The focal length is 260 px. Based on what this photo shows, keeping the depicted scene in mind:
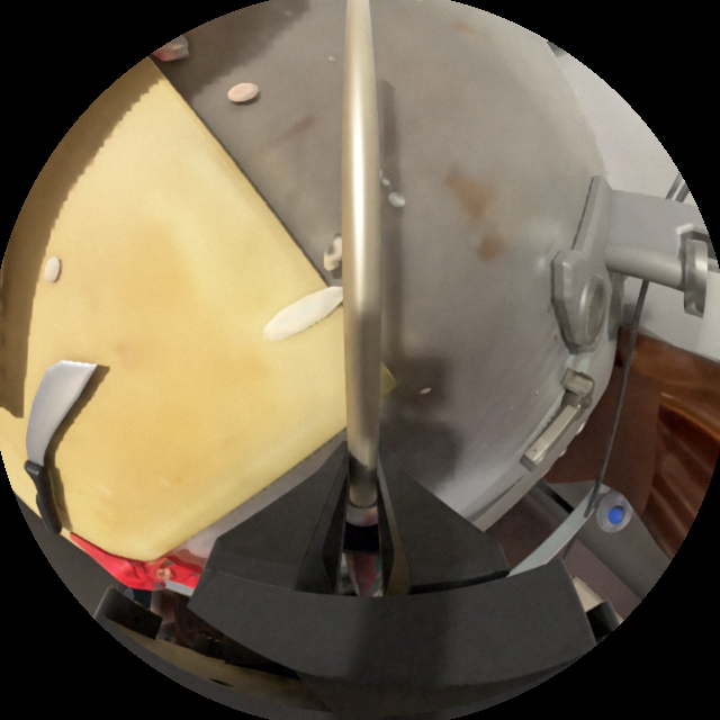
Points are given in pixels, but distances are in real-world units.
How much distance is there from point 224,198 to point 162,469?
6.99 inches

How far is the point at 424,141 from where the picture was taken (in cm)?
13.7

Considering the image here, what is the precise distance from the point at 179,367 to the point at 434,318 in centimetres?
17.9

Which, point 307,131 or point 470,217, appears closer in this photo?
point 307,131

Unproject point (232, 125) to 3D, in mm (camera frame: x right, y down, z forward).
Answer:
(-78, -144, 95)

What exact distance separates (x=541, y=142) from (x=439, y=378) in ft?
1.010

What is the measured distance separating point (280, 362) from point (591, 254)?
36.6cm

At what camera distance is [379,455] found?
8.9cm

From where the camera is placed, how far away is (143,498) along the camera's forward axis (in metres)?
0.132

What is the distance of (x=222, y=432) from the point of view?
0.140m

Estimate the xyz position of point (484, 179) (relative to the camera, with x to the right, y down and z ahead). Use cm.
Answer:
(10.6, -15.4, 16.2)

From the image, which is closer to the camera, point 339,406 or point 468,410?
point 339,406

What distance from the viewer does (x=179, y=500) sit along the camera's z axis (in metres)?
0.144

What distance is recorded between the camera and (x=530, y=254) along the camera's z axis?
207 millimetres

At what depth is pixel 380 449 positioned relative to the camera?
0.095 meters

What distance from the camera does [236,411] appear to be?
139mm

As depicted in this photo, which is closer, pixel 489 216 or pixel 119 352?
pixel 119 352
